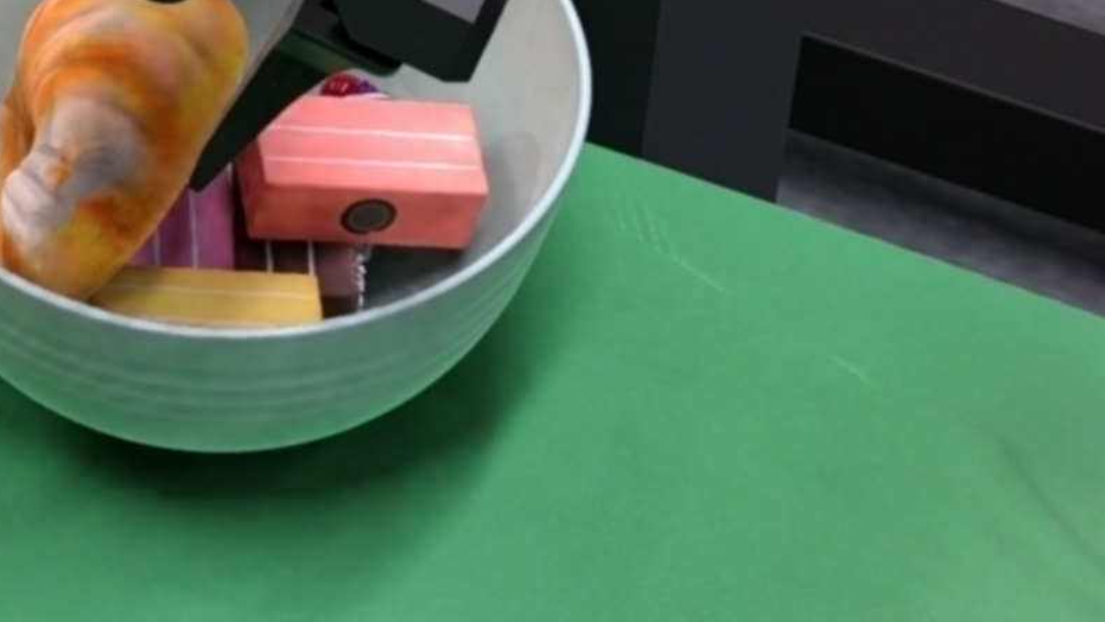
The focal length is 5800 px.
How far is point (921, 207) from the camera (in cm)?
264.0
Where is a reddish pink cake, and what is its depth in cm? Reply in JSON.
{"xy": [397, 151], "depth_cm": 159.2}
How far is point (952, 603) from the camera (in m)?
1.56
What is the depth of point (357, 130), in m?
1.59
